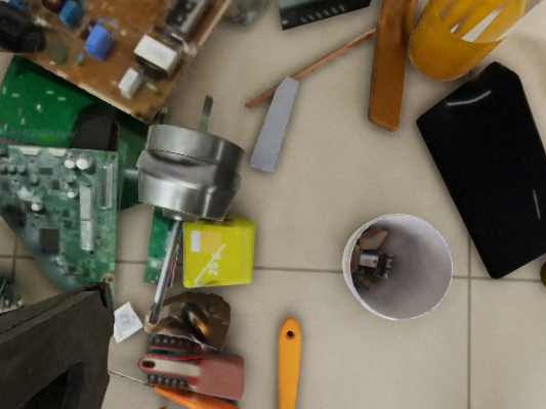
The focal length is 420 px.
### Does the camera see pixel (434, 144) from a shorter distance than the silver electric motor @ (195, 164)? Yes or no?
no

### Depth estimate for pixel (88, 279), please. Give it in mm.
353

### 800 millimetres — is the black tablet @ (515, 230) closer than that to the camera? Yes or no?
yes

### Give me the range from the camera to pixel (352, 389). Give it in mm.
357

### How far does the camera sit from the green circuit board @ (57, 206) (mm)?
339

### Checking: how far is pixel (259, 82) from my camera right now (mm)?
382

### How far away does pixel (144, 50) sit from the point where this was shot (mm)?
329

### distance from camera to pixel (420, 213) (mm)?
371

